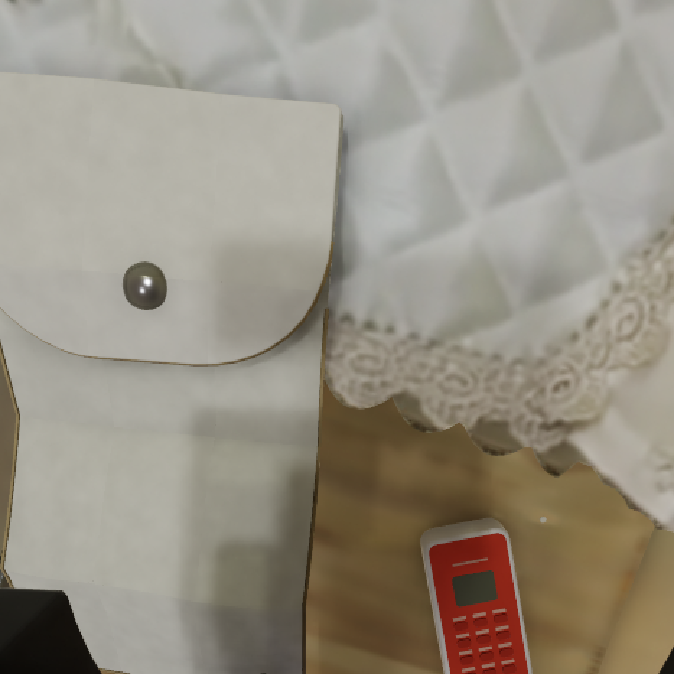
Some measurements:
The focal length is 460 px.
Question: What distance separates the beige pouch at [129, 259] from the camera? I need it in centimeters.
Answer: Depth: 12.0 cm.

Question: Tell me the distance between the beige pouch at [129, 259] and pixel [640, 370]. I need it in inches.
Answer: Straight line: 5.6 in.

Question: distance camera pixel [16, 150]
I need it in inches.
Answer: Depth: 4.8 in.

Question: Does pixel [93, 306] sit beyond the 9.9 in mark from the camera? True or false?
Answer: False.

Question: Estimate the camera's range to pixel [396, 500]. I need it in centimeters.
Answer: Around 26.3 cm.

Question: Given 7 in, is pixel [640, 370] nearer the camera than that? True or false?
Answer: True.

